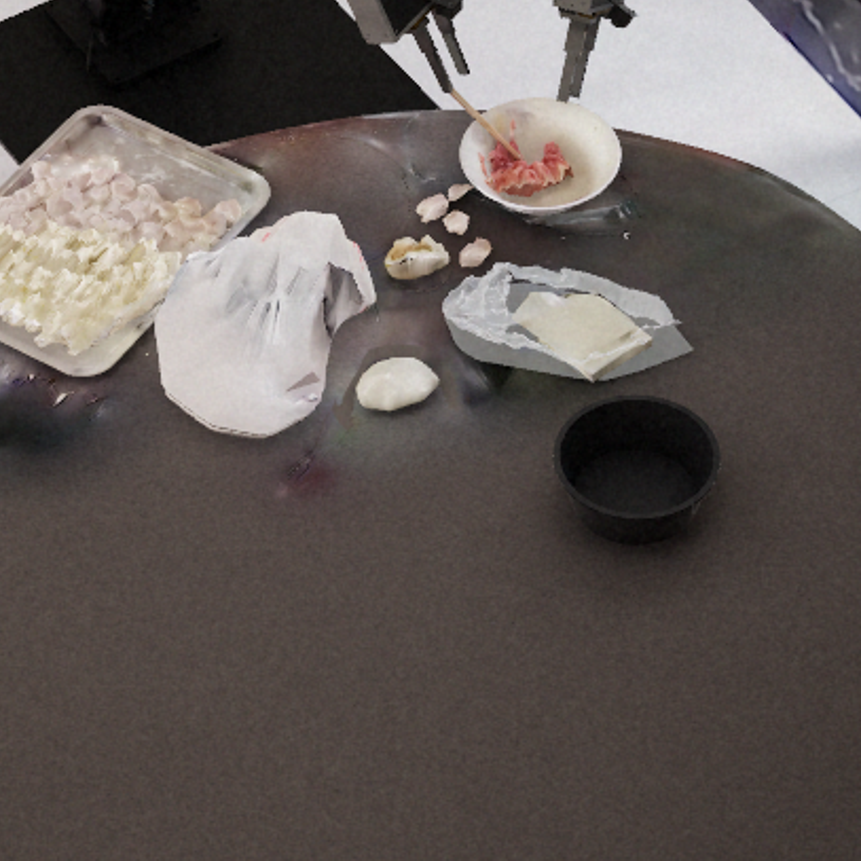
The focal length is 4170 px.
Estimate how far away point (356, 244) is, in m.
4.514
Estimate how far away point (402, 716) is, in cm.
415.7
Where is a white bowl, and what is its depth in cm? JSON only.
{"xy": [561, 125], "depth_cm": 467.4}
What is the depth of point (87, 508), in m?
4.357
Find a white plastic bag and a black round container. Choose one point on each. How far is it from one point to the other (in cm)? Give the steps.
White plastic bag: pixel (252, 358), depth ≈ 440.0 cm
Black round container: pixel (625, 481), depth ≈ 435.5 cm
Difference in the image plane ≈ 41.0 cm
Depth difference = 440.0 - 435.5 = 4.5 cm
Straight-line distance = √(difference in the image plane² + depth difference²) = √(41.0² + 4.5²) = 41.2 cm
